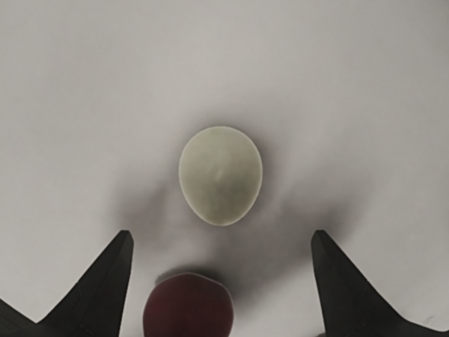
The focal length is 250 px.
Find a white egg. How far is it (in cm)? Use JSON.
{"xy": [212, 171], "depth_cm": 12.1}
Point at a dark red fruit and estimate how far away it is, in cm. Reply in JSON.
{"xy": [188, 332], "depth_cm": 15.2}
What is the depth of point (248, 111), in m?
0.154
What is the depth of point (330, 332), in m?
0.090
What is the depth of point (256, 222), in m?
0.187
